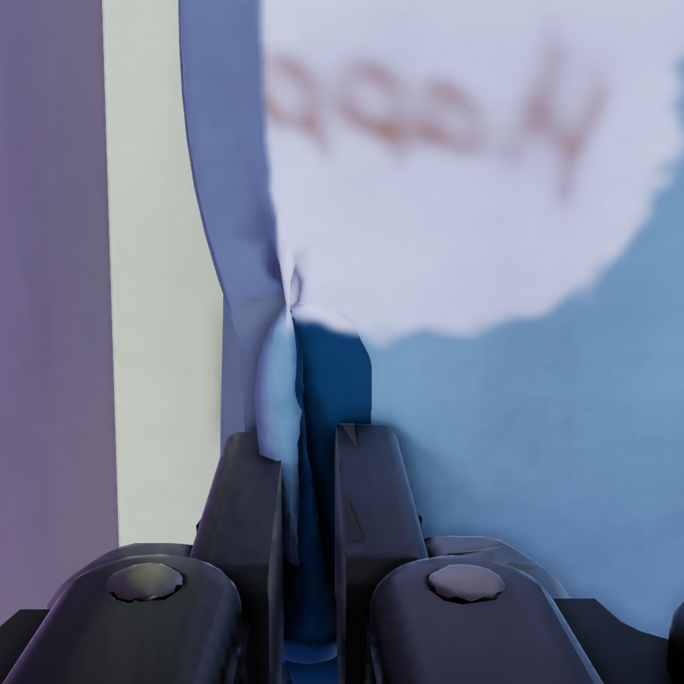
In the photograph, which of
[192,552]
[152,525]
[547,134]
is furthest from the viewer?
[152,525]

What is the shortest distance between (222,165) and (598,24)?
4.1 cm

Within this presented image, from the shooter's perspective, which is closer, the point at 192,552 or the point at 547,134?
the point at 192,552

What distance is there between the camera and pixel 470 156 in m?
0.096

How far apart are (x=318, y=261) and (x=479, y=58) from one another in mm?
27

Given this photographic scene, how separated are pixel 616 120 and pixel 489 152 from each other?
1.3cm

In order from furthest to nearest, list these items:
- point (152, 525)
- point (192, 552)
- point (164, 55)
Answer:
point (152, 525) > point (164, 55) > point (192, 552)

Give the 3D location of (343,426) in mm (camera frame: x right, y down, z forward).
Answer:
(0, 9, 101)

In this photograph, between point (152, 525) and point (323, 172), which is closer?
point (323, 172)

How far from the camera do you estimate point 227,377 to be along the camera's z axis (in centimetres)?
21.1

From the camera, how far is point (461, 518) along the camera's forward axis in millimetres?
105

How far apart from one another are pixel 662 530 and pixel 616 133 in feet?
0.142

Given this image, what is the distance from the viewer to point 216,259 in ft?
0.341

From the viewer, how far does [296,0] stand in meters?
0.095

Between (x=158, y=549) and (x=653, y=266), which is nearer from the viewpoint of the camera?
(x=158, y=549)

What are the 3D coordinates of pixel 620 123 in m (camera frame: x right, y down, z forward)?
(0.028, -0.022, 0.094)

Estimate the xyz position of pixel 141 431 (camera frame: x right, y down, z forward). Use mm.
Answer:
(-50, 22, 227)

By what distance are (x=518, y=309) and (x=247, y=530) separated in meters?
0.040

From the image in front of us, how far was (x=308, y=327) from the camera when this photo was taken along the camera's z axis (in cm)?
10.3

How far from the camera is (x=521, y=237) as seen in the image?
3.83 inches

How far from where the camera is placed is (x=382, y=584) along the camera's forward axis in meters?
0.062

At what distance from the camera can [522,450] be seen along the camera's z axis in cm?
10.2

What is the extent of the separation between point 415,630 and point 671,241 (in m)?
0.057
